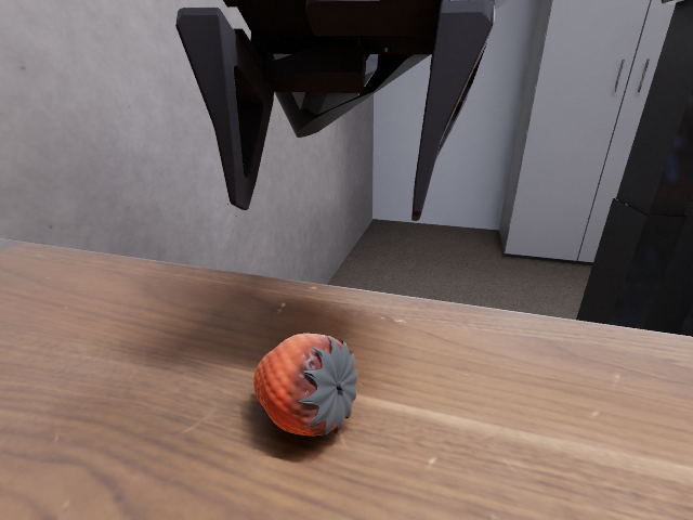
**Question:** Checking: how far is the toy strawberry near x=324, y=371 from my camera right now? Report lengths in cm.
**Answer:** The toy strawberry near x=324, y=371 appears at a camera distance of 16.0 cm.

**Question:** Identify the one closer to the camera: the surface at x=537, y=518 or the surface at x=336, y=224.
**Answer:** Depth-wise, of the surface at x=537, y=518 and the surface at x=336, y=224, the nearer is the surface at x=537, y=518.

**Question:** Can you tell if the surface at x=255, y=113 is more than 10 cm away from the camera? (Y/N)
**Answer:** Y

